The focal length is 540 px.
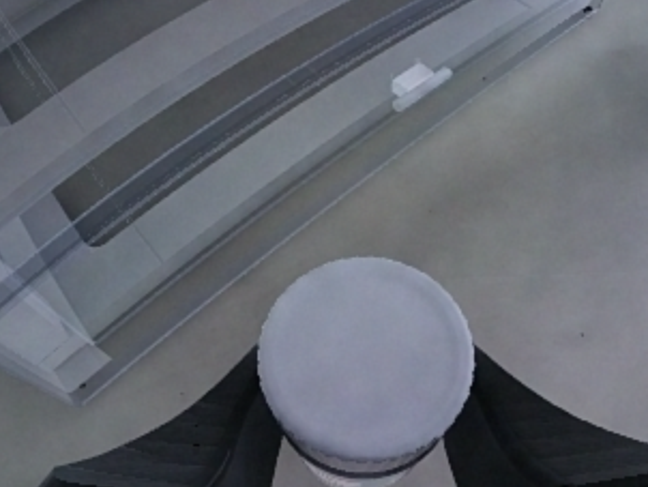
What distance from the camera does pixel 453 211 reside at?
21.2 cm

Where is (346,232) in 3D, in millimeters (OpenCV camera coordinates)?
(9, -4, 210)

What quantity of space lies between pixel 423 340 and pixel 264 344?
26 millimetres

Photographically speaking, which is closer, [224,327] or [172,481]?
[172,481]

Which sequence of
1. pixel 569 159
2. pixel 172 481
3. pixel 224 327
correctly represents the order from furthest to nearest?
pixel 569 159 → pixel 224 327 → pixel 172 481

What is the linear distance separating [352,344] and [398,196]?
13.7 cm

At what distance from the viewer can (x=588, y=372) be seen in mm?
176

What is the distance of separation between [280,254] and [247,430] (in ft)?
0.398

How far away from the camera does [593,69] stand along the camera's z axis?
0.253m

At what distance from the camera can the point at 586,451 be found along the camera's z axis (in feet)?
0.208

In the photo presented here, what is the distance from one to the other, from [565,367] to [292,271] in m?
0.107

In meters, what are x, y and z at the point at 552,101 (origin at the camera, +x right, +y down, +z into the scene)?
(0.111, -0.070, 0.241)

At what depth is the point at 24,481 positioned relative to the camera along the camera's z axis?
165 millimetres

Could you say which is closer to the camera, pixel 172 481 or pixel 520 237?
pixel 172 481

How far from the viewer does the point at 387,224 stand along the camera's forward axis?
211 millimetres

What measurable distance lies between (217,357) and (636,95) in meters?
0.240

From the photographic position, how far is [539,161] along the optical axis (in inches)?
8.79

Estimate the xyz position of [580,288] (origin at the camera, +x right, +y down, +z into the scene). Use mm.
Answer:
(99, 17, 193)

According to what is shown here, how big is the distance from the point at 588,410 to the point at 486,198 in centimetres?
9.4

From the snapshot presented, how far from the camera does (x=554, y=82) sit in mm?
248

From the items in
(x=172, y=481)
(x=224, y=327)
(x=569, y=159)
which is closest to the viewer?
(x=172, y=481)

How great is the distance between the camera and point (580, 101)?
0.241 m

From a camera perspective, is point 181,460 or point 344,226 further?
point 344,226
